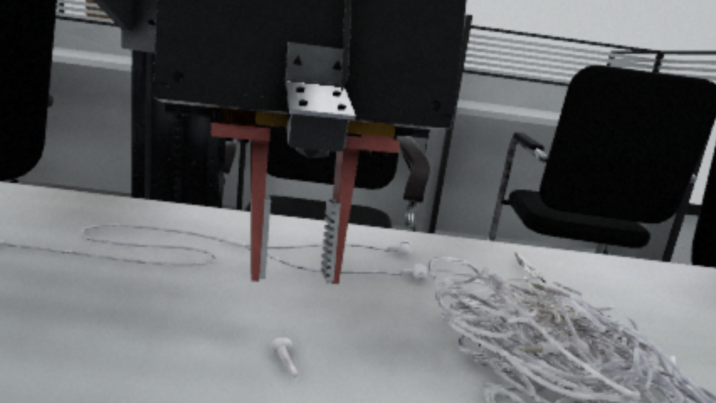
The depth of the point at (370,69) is 0.25 meters.
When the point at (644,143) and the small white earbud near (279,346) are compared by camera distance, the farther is the point at (644,143).
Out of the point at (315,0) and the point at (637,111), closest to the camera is the point at (315,0).
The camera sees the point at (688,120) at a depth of 1.55 meters.
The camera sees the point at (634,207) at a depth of 1.67 meters.
